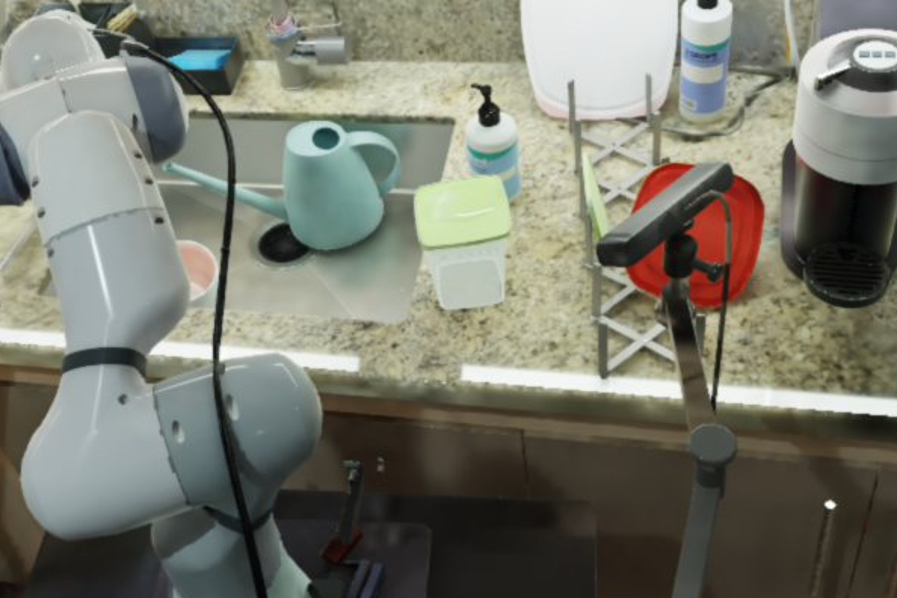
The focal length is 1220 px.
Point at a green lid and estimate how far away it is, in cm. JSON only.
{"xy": [449, 225], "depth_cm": 143.1}
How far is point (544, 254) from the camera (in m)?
1.551
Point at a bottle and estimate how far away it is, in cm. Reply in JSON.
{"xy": [701, 73], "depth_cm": 160.6}
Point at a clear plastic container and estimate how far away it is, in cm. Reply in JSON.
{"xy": [483, 263], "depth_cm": 144.3}
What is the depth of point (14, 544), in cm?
209.8
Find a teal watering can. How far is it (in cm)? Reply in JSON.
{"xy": [317, 171], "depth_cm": 174.7}
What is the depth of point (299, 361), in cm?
149.5
